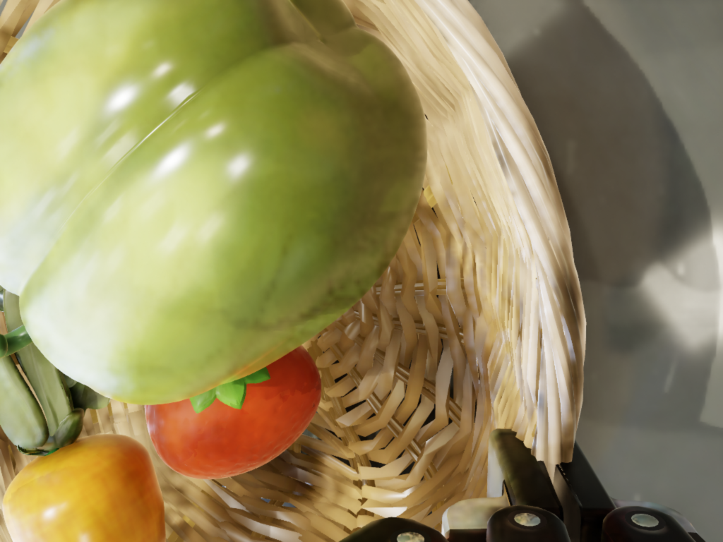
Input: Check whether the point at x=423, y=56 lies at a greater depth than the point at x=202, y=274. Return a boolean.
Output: True
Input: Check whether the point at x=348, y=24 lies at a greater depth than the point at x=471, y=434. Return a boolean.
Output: False
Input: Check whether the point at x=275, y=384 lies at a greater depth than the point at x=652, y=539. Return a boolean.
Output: True
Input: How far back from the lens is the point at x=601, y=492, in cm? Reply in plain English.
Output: 13.6 centimetres or so.
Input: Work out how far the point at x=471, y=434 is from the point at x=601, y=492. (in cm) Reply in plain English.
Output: That's roughly 7.7 centimetres.
